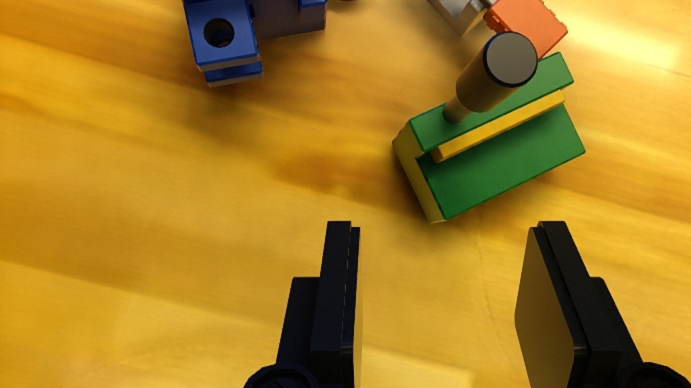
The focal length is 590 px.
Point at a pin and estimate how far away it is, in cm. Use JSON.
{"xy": [481, 78], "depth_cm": 18.8}
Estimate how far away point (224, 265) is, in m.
0.295
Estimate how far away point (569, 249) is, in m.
0.118
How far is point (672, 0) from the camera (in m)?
0.335
